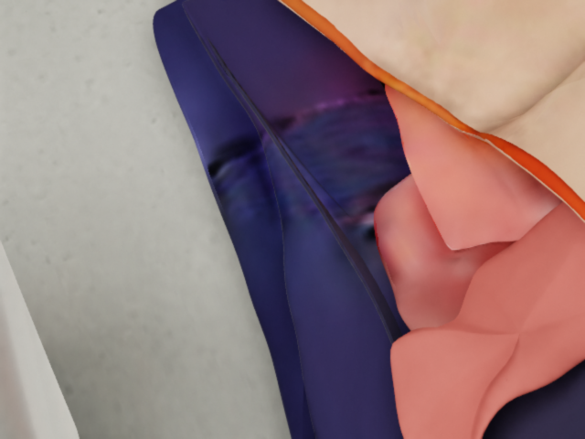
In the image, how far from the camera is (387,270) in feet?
1.74

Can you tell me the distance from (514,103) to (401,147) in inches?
2.19

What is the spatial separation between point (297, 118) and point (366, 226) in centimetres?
5.1

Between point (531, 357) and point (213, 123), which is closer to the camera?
point (531, 357)

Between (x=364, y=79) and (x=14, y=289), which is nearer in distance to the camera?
(x=14, y=289)

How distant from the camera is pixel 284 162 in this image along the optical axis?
0.56 meters

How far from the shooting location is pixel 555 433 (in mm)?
487

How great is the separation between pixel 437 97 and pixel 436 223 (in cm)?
4.4

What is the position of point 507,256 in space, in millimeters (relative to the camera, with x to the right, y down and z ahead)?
(67, 12, 514)

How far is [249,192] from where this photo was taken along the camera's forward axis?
55.9 centimetres

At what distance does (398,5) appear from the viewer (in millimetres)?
551

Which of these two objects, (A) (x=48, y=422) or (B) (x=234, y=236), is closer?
(A) (x=48, y=422)

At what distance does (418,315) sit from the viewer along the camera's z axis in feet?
1.65

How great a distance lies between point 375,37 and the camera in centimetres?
55.9

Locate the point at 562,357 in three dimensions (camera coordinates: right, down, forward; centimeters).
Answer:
(7.9, 4.0, 48.1)

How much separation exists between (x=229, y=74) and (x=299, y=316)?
9.9 cm

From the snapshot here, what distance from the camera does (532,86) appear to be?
1.725 ft

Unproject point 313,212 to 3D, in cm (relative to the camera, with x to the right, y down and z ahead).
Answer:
(0.7, -0.2, 54.4)

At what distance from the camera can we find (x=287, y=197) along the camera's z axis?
0.55 m

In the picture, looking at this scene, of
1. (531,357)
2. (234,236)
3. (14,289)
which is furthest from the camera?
(234,236)

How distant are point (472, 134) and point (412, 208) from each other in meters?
0.03

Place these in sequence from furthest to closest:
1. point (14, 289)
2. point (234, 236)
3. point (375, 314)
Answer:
1. point (234, 236)
2. point (375, 314)
3. point (14, 289)
